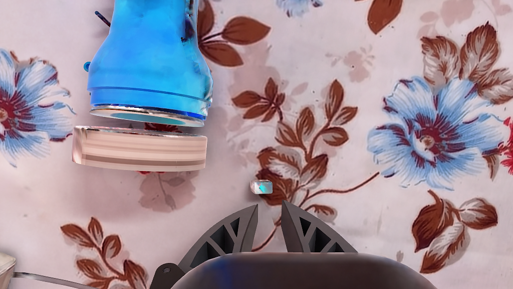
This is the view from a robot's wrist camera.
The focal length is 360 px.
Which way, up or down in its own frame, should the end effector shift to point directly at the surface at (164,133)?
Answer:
Up.
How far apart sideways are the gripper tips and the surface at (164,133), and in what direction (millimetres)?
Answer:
Left by 58 mm.
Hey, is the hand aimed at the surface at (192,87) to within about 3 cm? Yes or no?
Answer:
No.
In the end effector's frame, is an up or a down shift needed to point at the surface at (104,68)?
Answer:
Up.
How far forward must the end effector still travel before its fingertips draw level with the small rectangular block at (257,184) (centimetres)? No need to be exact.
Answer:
2 cm.
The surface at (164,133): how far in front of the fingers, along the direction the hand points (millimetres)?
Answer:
40 mm.
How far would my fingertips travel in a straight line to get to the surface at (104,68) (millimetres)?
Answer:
100 mm.
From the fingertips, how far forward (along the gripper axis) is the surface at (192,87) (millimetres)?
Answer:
9 mm.
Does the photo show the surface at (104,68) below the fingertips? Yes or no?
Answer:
No.
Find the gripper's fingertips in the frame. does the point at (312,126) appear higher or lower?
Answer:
Higher.
